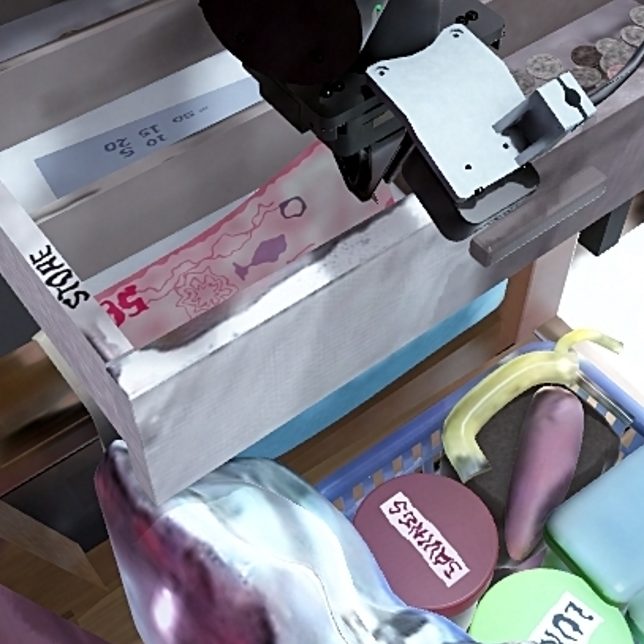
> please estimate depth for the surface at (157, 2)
Around 59.8 cm
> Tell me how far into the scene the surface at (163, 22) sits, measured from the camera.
Around 60.6 cm
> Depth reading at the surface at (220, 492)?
Around 56.5 cm
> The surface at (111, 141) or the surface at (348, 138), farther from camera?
The surface at (111, 141)
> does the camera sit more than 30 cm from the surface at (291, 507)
Yes
